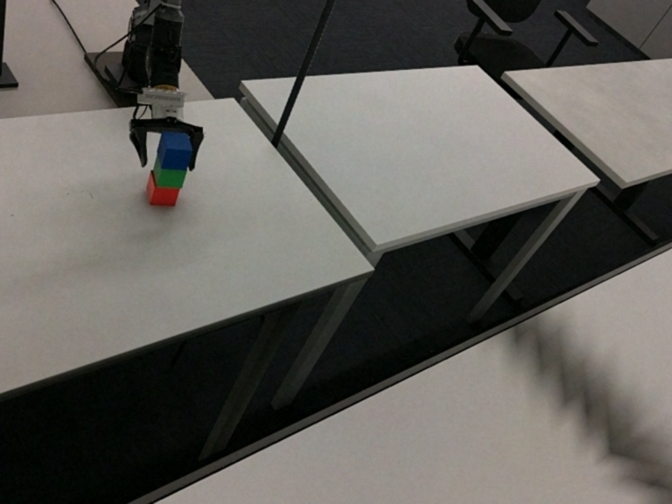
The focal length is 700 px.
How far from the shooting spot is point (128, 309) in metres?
1.200

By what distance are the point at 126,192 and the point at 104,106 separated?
1.092ft

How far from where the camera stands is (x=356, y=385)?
2233 mm

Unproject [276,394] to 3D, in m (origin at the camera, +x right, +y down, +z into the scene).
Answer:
(-0.171, 0.411, 2.026)

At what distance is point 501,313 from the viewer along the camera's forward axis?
2751 millimetres

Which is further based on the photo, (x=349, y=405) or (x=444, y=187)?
(x=349, y=405)

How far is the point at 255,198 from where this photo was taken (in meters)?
1.525

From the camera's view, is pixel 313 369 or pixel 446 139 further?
pixel 313 369

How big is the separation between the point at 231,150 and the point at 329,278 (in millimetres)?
406

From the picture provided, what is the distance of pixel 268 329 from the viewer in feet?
4.816

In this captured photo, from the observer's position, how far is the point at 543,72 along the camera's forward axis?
2660 mm

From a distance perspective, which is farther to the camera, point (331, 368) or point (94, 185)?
point (331, 368)

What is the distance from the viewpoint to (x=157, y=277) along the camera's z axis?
50.02 inches

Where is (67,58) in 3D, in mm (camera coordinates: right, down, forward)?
(-645, -466, 1686)

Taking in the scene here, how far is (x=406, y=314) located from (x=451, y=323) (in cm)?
18.8

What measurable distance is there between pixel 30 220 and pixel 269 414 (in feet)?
3.320

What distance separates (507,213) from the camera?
6.471 feet
